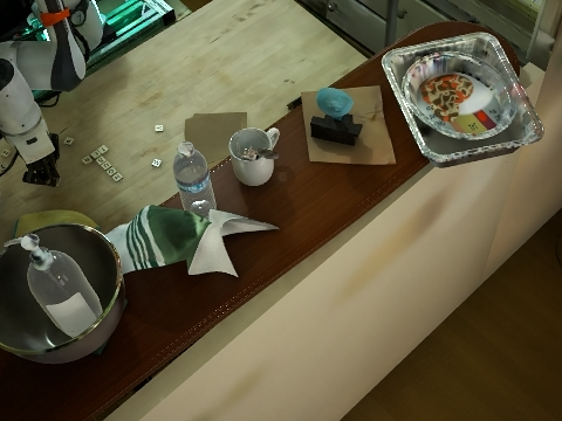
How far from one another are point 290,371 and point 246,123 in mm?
586

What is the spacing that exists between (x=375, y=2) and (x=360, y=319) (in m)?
1.179

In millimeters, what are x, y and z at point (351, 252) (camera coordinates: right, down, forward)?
(145, 85, 1710)

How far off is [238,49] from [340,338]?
2.503 ft

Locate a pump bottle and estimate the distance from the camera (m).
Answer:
(61, 302), 1.383 m

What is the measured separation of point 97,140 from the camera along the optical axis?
1.970 metres

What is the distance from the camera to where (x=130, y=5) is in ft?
7.429

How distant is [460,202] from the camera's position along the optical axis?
202.8cm

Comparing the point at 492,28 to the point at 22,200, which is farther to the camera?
the point at 492,28

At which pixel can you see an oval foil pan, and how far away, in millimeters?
[506, 118], 1663 millimeters

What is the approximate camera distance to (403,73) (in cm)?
179.6

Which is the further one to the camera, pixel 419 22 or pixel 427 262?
pixel 419 22

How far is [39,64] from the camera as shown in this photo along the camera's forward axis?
162.2 cm

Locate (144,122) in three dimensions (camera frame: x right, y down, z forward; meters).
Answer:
(-0.324, -0.210, 1.992)

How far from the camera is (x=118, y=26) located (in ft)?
7.391

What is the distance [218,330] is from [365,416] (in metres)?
1.097

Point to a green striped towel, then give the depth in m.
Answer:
[155,232], 1.521 m

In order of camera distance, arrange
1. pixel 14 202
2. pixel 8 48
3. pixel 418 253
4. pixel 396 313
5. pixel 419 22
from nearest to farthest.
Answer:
pixel 8 48
pixel 14 202
pixel 418 253
pixel 396 313
pixel 419 22

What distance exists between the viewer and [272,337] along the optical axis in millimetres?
1691

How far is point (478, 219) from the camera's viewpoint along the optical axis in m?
2.229
